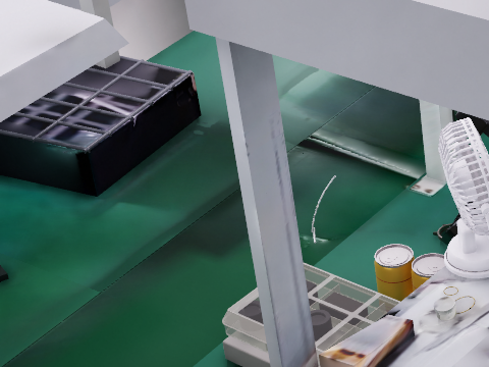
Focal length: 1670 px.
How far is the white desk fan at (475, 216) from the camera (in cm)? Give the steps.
True size ≈ 21.3 cm
Edges: (470, 120), (479, 278)
Apparent size = √((479 − 470)² + (278 − 120)²) = 158 px
Depth = focal length × true size ÷ apparent size = 1670 × 21.3 ÷ 158 = 225.1 cm
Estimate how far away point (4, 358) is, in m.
2.390
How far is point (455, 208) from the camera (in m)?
2.587
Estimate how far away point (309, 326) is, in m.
2.021
